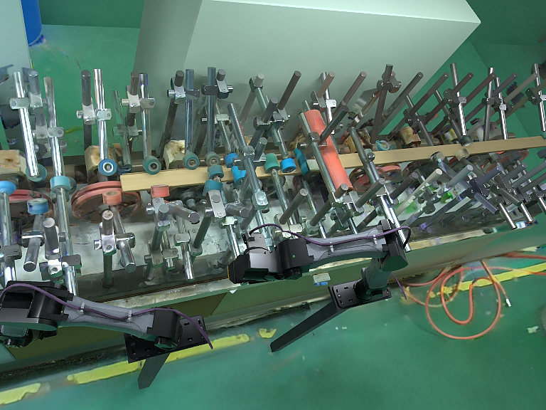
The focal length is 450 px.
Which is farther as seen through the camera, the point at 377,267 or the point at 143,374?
the point at 143,374

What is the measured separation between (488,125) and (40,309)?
1896 millimetres

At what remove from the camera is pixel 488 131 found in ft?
6.610

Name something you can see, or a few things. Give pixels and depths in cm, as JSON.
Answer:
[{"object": "tan wooden board", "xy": [380, 156], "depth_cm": 172.2}]

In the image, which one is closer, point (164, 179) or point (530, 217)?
point (164, 179)

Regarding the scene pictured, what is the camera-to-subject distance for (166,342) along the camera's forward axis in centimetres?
105.6

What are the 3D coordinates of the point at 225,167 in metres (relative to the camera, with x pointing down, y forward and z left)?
(-0.123, 1.476, 0.156)

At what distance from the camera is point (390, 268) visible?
1.083 meters

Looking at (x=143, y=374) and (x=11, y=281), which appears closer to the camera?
(x=11, y=281)

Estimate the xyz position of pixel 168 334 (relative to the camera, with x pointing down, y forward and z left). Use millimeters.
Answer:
(304, 1049, 246)

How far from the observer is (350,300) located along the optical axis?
4.577 feet

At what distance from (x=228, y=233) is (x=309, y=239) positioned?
39.1 cm

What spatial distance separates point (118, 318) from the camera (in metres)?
1.004

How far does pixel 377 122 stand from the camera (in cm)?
169.9

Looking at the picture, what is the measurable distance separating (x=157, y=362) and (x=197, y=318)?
0.926ft

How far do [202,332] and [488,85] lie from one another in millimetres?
1654

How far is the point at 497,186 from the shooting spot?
66.14 inches

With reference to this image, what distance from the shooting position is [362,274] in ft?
4.371
